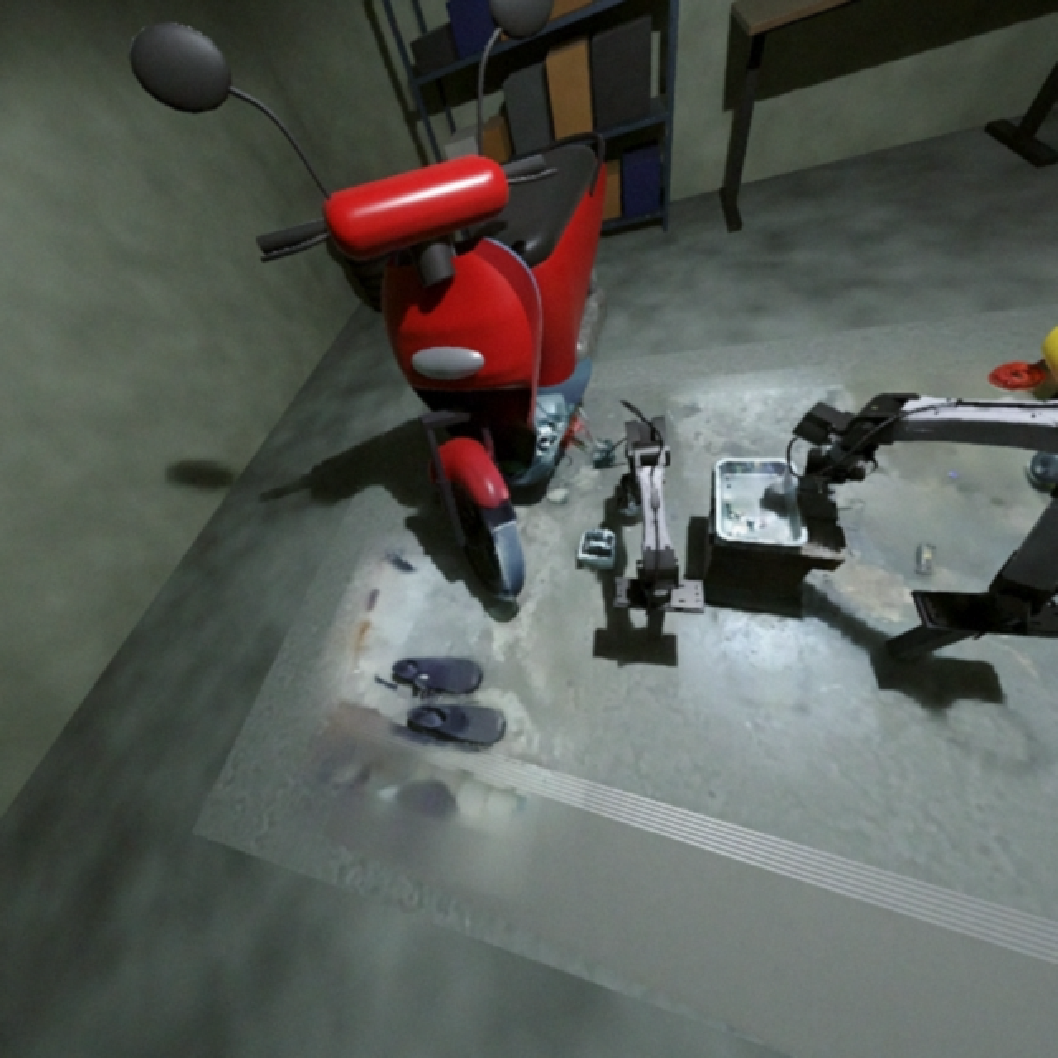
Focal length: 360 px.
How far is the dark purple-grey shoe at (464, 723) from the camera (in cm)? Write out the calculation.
Actual size ~ 31.7 cm
Endpoints: (406, 716), (505, 728)
Size in pixels = sqrt((505 - 406)**2 + (728 - 716)**2) = 100 px
Distance from the camera = focal length * actual size / size in pixels = 360 * 31.7 / 100 = 114.1 cm
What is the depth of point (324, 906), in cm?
99.8
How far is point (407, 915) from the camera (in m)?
0.94
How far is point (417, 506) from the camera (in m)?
1.71
